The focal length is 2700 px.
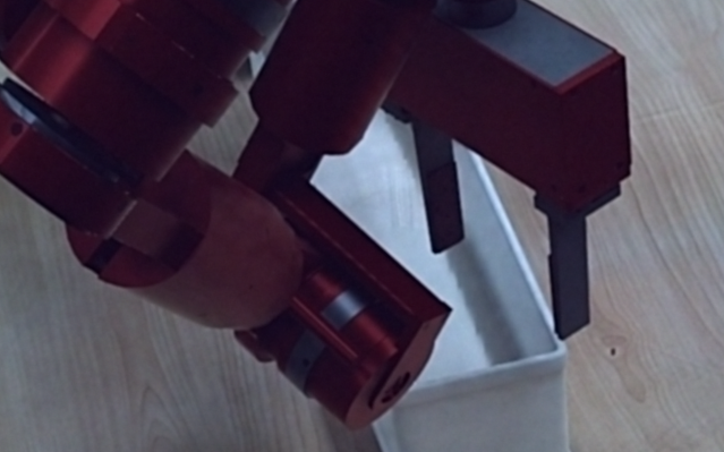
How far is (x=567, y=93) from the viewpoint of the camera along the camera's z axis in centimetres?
127.7

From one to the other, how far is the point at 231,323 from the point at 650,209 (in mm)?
568

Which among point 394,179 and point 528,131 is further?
point 394,179

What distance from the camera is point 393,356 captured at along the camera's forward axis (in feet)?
4.269

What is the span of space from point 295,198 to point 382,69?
89 mm

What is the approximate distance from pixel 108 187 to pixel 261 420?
2.019ft

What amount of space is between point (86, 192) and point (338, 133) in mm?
293

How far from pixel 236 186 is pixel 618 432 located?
0.469m

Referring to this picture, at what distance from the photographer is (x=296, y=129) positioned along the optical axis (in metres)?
1.290

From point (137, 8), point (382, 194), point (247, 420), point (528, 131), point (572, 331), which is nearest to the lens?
point (137, 8)

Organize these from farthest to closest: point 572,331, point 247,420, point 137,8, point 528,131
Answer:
1. point 247,420
2. point 572,331
3. point 528,131
4. point 137,8

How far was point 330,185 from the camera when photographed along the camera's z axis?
1.769 metres

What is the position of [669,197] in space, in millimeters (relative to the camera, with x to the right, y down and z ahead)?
(198, -18, 1743)

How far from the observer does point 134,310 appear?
5.624 feet

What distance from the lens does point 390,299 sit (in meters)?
1.298

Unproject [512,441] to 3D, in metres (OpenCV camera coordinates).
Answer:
(0.085, 0.122, 1.523)

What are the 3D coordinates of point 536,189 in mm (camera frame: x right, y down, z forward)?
(86, -18, 1334)

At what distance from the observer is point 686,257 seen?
1.695 m

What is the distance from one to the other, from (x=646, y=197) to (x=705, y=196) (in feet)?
0.124

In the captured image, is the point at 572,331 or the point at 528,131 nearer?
the point at 528,131

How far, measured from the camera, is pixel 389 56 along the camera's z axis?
1.271 m

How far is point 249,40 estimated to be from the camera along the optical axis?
1.026 meters

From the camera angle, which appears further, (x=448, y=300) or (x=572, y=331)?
(x=448, y=300)
